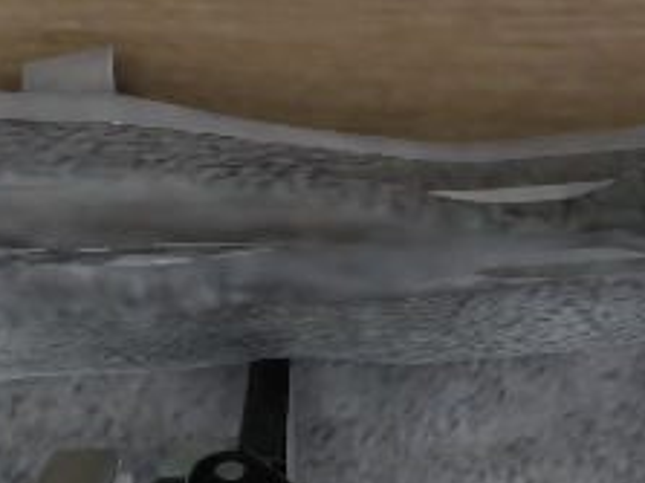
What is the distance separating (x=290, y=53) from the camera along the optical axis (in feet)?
0.522

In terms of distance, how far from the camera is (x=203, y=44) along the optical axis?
0.519 ft

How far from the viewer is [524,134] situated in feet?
0.539

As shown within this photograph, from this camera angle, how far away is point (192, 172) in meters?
0.123

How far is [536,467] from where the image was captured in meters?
0.173

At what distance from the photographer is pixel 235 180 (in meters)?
0.122

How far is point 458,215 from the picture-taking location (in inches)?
4.68

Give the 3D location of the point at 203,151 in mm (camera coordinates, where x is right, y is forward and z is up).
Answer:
(-17, 129, 13)

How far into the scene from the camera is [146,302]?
0.120 metres

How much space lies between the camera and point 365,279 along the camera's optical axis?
0.396 feet

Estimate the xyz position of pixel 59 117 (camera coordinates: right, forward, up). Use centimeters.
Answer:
(-4.2, 13.9, 1.9)
